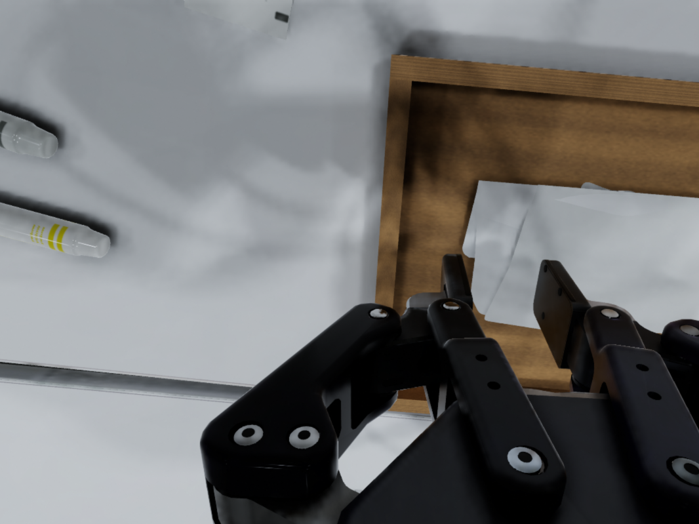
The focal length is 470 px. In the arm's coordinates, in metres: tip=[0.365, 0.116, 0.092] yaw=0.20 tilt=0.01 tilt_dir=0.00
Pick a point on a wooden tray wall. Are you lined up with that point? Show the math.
Wooden tray wall: pixel (399, 113)
Going straight down, the gripper lands at: (483, 242)
Error right in the image ≈ -0.038 m
Error up in the image ≈ 0.053 m
Image right, in the arm's axes = (cos(yaw), sin(yaw)) = (cos(0.20), sin(0.20)) = (0.980, 0.199)
Image up, in the arm's axes = (-sin(yaw), cos(yaw)) = (-0.199, 0.980)
Move = error right × image right + error up × image up = -0.038 × (0.980, 0.199) + 0.053 × (-0.199, 0.980) = (-0.048, 0.044) m
Target = tip + move = (0.365, 0.116) + (-0.048, 0.044) = (0.317, 0.160) m
Length of the move = √((-0.048)² + 0.044²) = 0.065 m
Lined up (within 0.02 m)? 0.065 ≥ 0.02, so no
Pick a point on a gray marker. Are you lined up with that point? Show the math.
Gray marker: pixel (33, 142)
Going straight down, the gripper lands at: (483, 242)
Error right in the image ≈ -0.188 m
Error up in the image ≈ 0.034 m
Image right, in the arm's axes = (cos(yaw), sin(yaw)) = (cos(0.20), sin(0.20)) = (0.980, 0.199)
Image up, in the arm's axes = (-sin(yaw), cos(yaw)) = (-0.199, 0.980)
Move = error right × image right + error up × image up = -0.188 × (0.980, 0.199) + 0.034 × (-0.199, 0.980) = (-0.191, -0.004) m
Target = tip + move = (0.365, 0.116) + (-0.191, -0.004) = (0.174, 0.112) m
Length of the move = √((-0.191)² + (-0.004)²) = 0.191 m
Lined up (within 0.02 m)? 0.191 ≥ 0.02, so no
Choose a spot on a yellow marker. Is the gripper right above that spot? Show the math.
Yellow marker: pixel (1, 220)
Going straight down, the gripper lands at: (483, 242)
Error right in the image ≈ -0.210 m
Error up in the image ≈ -0.001 m
Image right, in the arm's axes = (cos(yaw), sin(yaw)) = (cos(0.20), sin(0.20)) = (0.980, 0.199)
Image up, in the arm's axes = (-sin(yaw), cos(yaw)) = (-0.199, 0.980)
Move = error right × image right + error up × image up = -0.210 × (0.980, 0.199) + (-0.001) × (-0.199, 0.980) = (-0.206, -0.043) m
Target = tip + move = (0.365, 0.116) + (-0.206, -0.043) = (0.159, 0.073) m
Length of the move = √((-0.206)² + (-0.043)²) = 0.210 m
Lined up (within 0.02 m)? 0.210 ≥ 0.02, so no
